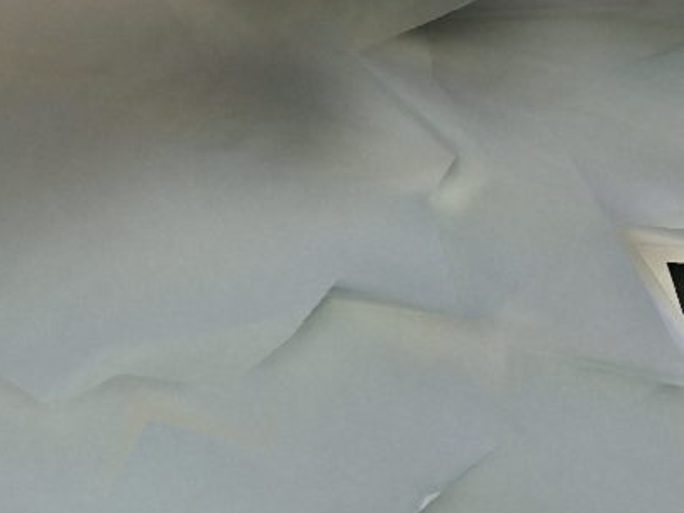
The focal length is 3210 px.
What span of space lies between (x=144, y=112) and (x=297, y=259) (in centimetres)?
2.7

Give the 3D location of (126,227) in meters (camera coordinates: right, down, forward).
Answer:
(-0.026, -0.003, 0.387)

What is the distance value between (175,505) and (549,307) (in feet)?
0.165

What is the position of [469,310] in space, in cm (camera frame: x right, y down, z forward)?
(1.5, 0.6, 38.1)

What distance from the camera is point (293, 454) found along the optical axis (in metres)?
0.378

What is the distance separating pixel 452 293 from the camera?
382mm

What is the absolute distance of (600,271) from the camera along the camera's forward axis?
383mm

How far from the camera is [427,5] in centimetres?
39.6

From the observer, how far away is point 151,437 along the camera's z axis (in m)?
0.380

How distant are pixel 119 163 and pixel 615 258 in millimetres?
61

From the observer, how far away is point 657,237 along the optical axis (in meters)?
0.387

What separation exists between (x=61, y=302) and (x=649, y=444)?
7.2cm

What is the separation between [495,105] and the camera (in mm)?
393

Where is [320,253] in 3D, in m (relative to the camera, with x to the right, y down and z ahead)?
(-0.003, 0.000, 0.385)

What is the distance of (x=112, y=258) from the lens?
38.5cm

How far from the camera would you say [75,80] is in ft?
1.293
